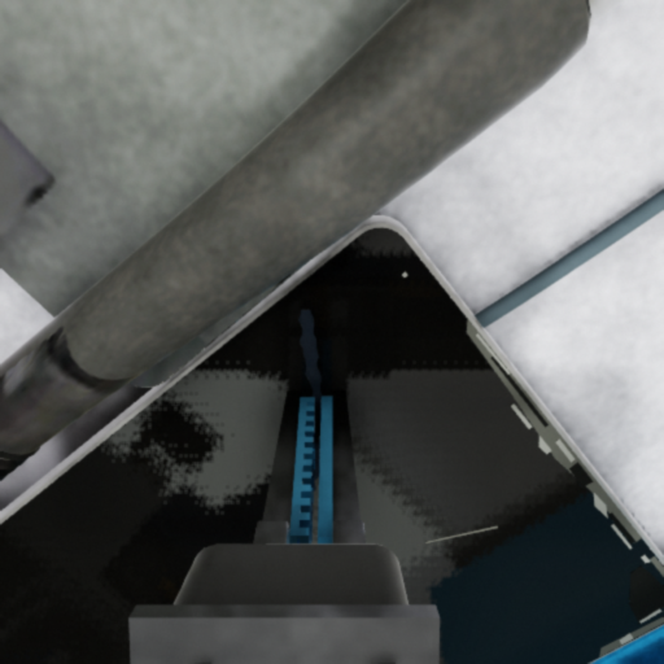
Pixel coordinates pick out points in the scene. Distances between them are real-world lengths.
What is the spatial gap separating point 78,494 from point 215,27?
0.131 meters

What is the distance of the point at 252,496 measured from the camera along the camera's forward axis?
17.6 centimetres

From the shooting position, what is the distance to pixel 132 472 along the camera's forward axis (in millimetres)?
172

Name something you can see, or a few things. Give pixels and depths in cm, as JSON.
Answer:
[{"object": "hot air gun", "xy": [471, 52], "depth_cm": 9.9}, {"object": "thin blue-grey rod", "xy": [621, 230], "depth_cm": 15.0}]

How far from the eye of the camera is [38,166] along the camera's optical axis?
0.434 ft

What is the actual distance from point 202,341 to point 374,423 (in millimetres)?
52

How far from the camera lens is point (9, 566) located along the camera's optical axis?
18.5 cm

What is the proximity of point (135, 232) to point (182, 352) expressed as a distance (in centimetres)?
3.1

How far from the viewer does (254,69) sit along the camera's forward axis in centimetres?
12.5

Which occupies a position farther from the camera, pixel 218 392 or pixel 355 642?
pixel 218 392

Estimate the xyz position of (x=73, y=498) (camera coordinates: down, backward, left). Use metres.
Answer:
(0.049, -0.176, 0.076)

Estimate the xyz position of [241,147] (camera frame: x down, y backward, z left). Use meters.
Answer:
(-0.040, -0.131, 0.020)

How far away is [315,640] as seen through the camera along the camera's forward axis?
0.052 metres

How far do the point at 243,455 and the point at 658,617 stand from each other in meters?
0.145

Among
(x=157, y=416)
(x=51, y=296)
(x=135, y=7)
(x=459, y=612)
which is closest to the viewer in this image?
(x=135, y=7)

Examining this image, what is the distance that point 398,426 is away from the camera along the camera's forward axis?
16.7 cm

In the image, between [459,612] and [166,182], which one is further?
[459,612]

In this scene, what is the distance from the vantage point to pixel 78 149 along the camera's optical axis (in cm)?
13.1
